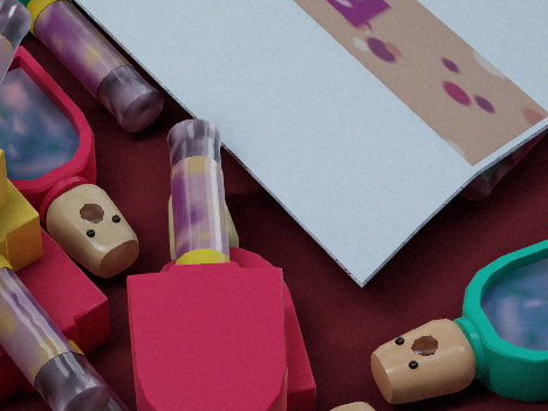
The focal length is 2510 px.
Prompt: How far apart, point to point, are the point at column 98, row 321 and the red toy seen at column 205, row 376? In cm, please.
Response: 7.7

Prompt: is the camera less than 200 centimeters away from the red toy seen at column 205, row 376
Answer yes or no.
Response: yes

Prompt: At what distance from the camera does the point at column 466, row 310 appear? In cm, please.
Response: 95.0

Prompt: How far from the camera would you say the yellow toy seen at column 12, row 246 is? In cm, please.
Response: 94.7

